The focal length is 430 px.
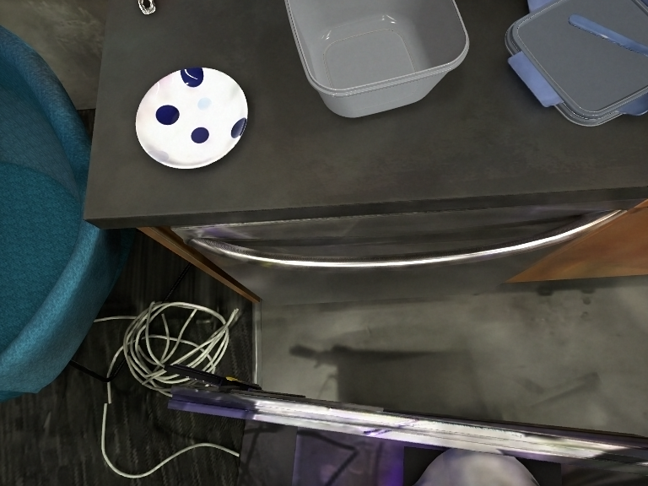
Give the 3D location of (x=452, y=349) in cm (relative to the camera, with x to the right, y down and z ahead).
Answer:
(38.1, 31.6, 127.1)

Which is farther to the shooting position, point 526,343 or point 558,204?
point 526,343

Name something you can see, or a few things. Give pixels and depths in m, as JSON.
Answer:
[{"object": "blue plastic utensil", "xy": [624, 42], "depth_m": 0.512}, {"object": "polka dot plate", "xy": [170, 131], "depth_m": 0.534}]

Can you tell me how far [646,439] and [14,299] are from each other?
114.5 cm

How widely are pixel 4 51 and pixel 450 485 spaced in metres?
0.88

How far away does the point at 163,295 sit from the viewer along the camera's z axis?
54.11 inches

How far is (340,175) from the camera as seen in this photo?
1.667ft

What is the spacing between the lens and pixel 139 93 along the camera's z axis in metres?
0.56

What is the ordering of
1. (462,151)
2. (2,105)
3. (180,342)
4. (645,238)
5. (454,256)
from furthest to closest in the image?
1. (180,342)
2. (2,105)
3. (645,238)
4. (454,256)
5. (462,151)

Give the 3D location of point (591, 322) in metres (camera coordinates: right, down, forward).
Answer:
(0.790, 0.235, 1.266)

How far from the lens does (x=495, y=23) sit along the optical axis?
0.55m

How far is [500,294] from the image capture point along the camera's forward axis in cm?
130.5

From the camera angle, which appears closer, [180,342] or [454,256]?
[454,256]

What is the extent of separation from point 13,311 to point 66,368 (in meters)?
0.47

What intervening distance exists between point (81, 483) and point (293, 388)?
66.3 cm

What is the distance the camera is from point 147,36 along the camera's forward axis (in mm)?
584

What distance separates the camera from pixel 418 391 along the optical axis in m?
1.24

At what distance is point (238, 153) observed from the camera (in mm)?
525
